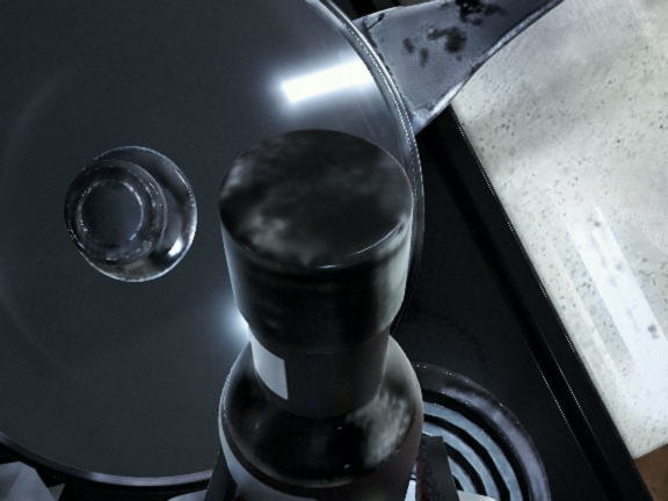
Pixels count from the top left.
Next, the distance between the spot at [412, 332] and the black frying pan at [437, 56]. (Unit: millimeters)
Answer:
166
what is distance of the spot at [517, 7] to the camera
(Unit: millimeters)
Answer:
312
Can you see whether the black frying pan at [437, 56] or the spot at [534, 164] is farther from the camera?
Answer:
spot at [534, 164]
